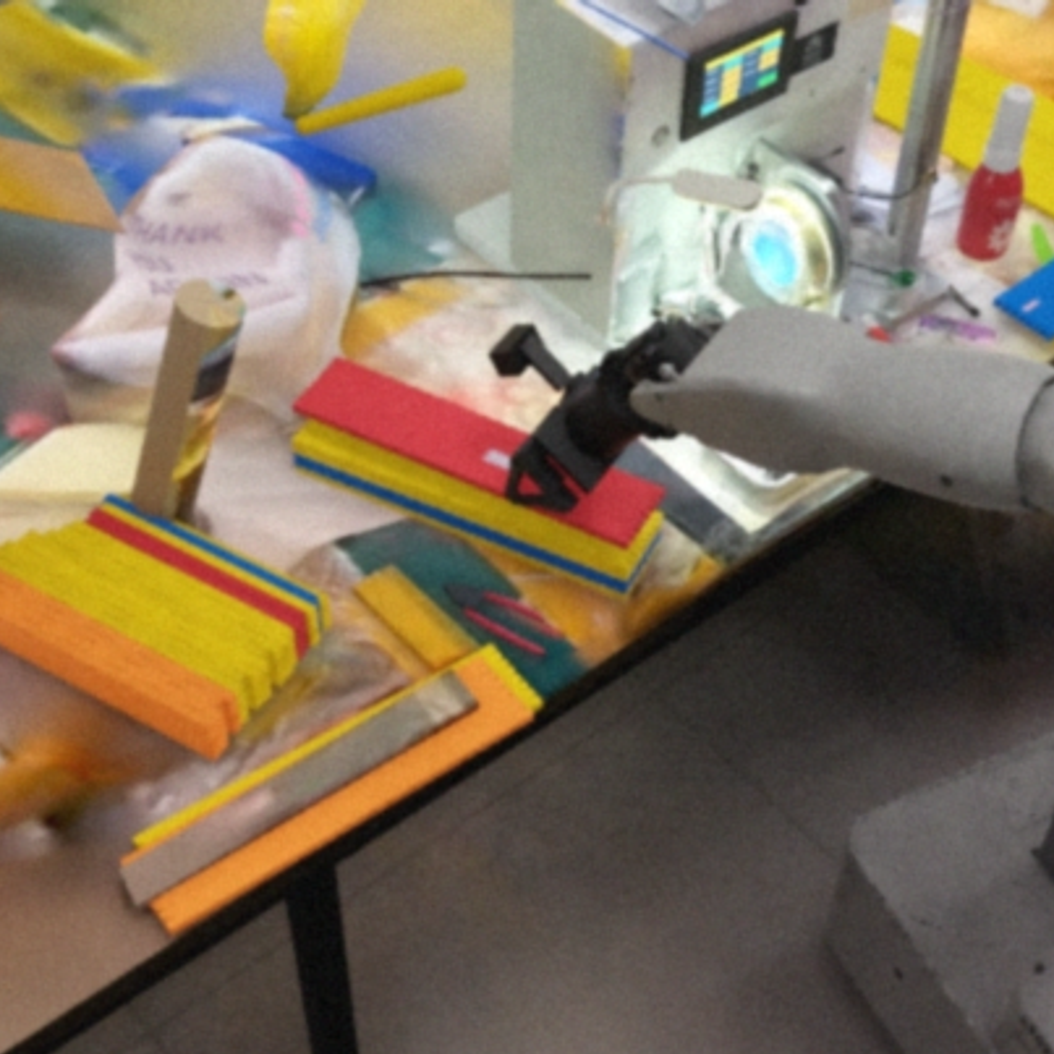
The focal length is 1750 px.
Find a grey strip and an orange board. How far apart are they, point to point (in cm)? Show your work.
Grey strip: at (202, 846), depth ≈ 132.9 cm
Orange board: at (124, 642), depth ≈ 141.9 cm
Difference across the image ≈ 17.6 cm
Depth difference = 141.9 - 132.9 = 9.0 cm
Straight-line distance = √(difference across the image² + depth difference²) = √(17.6² + 9.0²) = 19.8 cm
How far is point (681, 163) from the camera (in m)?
1.625
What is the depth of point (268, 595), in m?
1.460
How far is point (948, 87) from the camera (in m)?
1.675
